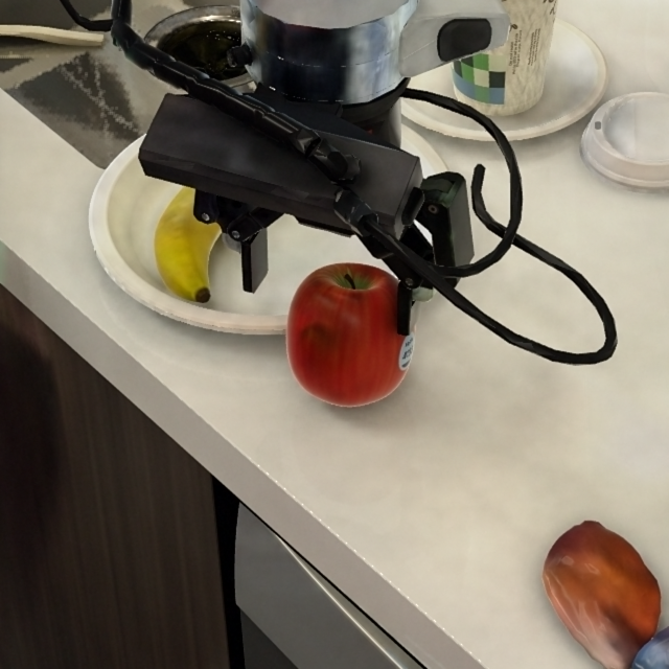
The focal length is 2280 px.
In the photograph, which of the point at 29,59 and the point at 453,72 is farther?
the point at 29,59

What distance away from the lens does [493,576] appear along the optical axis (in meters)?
1.185

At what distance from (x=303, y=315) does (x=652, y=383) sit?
20.6cm

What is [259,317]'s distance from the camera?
4.288 feet

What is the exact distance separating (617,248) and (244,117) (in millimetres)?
372

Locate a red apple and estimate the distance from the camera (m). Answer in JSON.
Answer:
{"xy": [362, 354], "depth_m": 1.233}

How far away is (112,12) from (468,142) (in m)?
0.364

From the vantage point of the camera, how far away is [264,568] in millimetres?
1303

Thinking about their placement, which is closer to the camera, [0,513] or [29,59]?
[0,513]

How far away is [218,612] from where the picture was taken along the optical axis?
1420 mm

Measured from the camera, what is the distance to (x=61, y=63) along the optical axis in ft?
6.046

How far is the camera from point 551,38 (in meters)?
1.458

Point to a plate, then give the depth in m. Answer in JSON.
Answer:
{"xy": [199, 325], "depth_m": 1.311}

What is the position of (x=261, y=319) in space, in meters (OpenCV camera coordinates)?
(-0.042, -0.009, 1.306)

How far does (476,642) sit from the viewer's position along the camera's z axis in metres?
1.153

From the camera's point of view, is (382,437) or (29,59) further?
(29,59)

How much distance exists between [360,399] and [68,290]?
0.215m

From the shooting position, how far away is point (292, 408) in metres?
1.283

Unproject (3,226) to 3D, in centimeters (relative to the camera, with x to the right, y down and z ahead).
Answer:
(-20.5, -6.7, 141.1)
